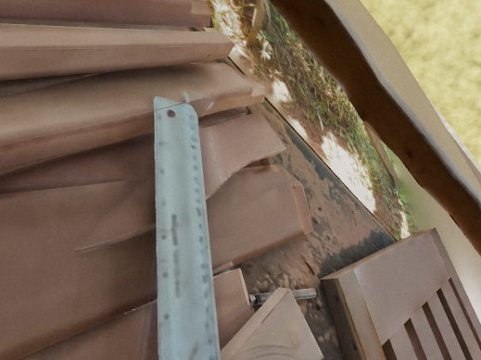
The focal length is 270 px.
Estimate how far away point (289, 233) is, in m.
0.305
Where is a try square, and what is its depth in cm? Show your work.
Pixel: (185, 183)
Edge pixels: (155, 234), (208, 232)
Span in pixels = √((208 - 155)² + (234 - 232)²) = 53 px
Actual span ≈ 3.7 cm
Distance from the camera = focal length × actual span / span in pixels = 270 × 3.7 / 53 = 18.8 cm
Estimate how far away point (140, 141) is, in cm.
22.7
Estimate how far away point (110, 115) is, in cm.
19.4
